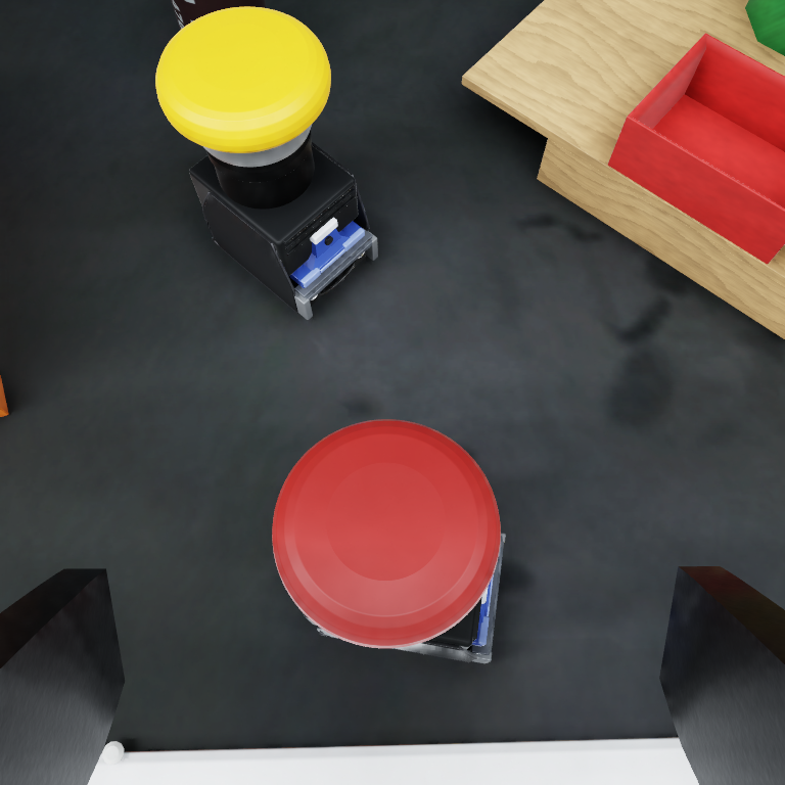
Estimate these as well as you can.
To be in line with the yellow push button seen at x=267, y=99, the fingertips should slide 27 millimeters to the left.
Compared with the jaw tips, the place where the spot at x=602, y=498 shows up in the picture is higher.
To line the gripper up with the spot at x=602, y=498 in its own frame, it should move 56 millimeters to the right and 28 millimeters down.
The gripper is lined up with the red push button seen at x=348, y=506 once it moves 8 millimeters to the left and 7 millimeters up.
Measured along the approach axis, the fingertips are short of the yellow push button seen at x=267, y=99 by 84 millimeters.
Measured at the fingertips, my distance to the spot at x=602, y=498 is 106 millimeters.
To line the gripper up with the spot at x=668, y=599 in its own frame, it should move 70 millimeters to the right and 47 millimeters down.
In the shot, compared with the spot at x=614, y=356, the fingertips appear lower.
